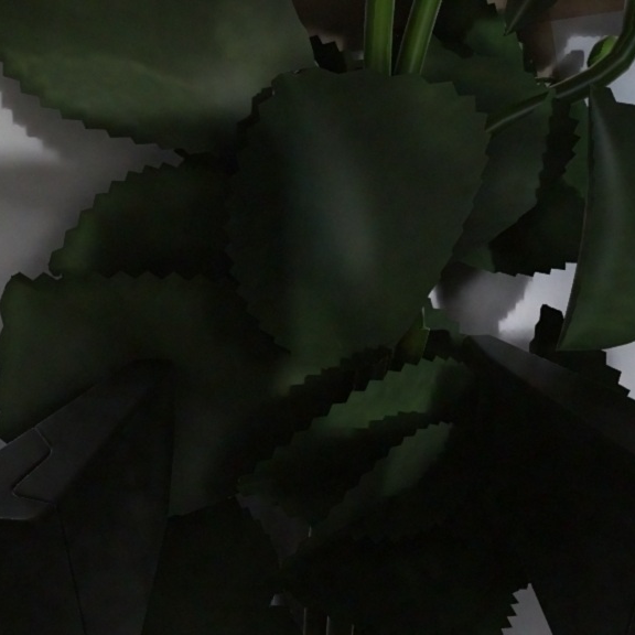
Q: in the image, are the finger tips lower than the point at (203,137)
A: Yes
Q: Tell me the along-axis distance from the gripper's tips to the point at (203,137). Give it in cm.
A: 0.7 cm
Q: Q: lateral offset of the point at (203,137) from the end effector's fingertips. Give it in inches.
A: Left 0.7 in
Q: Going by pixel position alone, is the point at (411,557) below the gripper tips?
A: Yes
